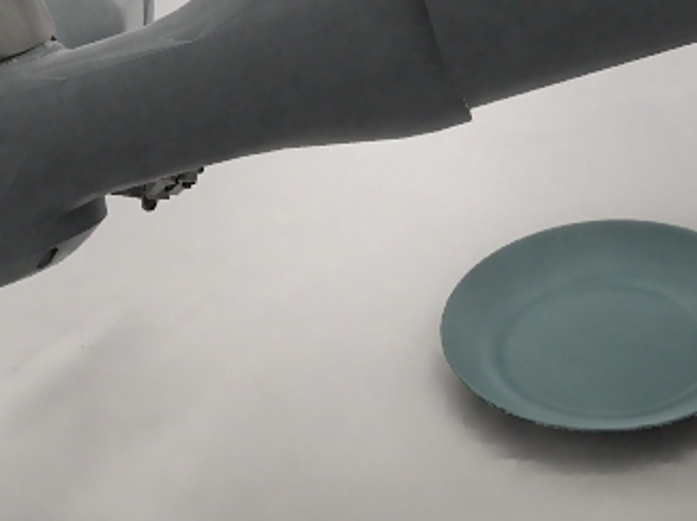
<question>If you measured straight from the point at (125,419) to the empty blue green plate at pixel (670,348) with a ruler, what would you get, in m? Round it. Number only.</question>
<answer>0.3</answer>
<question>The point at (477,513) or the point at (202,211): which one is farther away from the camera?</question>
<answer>point at (202,211)</answer>
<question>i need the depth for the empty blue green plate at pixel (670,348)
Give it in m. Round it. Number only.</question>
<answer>1.4</answer>
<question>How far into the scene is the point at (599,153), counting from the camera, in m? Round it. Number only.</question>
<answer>1.6</answer>
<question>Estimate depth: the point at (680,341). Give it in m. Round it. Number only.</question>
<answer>1.4</answer>
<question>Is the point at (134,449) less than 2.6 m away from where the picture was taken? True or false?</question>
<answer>True.</answer>
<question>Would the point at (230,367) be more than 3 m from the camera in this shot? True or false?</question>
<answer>False.</answer>
